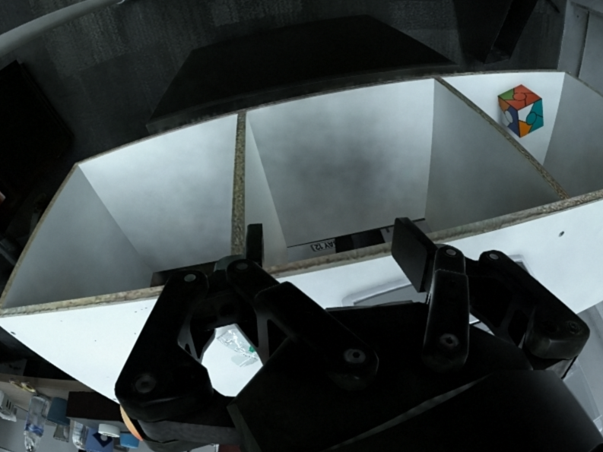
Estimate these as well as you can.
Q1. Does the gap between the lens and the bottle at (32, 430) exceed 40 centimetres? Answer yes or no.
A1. yes

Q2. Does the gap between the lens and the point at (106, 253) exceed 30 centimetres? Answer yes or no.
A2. yes

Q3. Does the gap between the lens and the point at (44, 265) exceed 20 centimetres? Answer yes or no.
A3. yes

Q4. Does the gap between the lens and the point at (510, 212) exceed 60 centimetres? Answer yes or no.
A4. no

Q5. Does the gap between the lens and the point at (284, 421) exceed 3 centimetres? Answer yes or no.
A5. yes

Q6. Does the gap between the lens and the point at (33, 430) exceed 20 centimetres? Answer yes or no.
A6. yes

